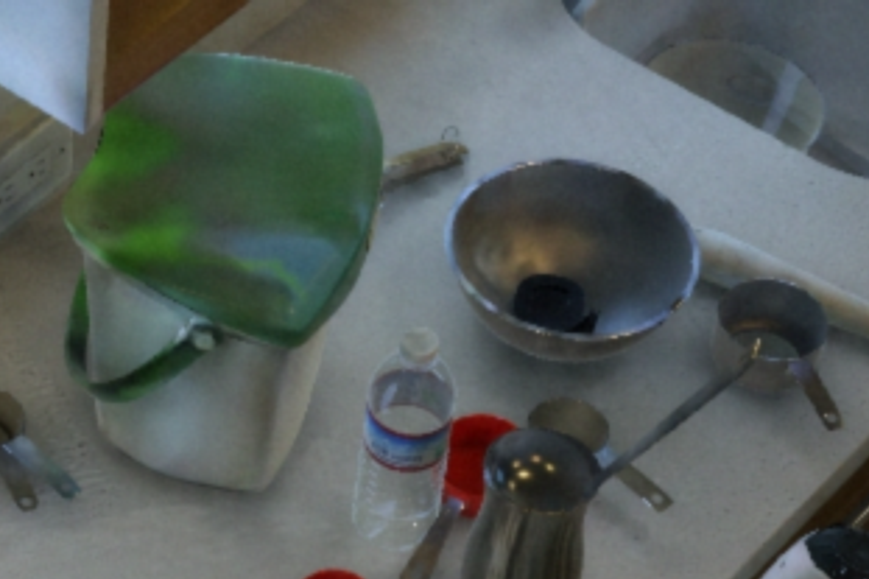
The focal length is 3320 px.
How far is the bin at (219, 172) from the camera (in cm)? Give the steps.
Actual span ≈ 31.2 cm
Edge pixels: (125, 458), (280, 61)
Span in the image = √((280 − 125)² + (458 − 61)²) = 426 px
Distance = focal length × actual span / span in the image = 3320 × 31.2 / 426 = 243.2 cm
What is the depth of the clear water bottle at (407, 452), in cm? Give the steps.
Actual span ≈ 6.2 cm
Edge pixels: (360, 445), (447, 458)
Span in the image = √((447 − 360)² + (458 − 445)²) = 88 px
Distance = focal length × actual span / span in the image = 3320 × 6.2 / 88 = 233.9 cm
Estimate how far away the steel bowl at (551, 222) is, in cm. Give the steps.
Actual span ≈ 19.5 cm
Edge pixels: (447, 260), (701, 260)
Span in the image = 701 − 447 = 254 px
Distance = focal length × actual span / span in the image = 3320 × 19.5 / 254 = 254.9 cm
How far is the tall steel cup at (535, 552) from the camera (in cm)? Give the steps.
Actual span ≈ 8.2 cm
Edge pixels: (467, 537), (583, 563)
Span in the image = √((583 − 467)² + (563 − 537)²) = 119 px
Distance = focal length × actual span / span in the image = 3320 × 8.2 / 119 = 228.8 cm
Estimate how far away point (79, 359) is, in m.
2.443
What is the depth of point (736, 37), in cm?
309.5
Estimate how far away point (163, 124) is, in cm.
238.2
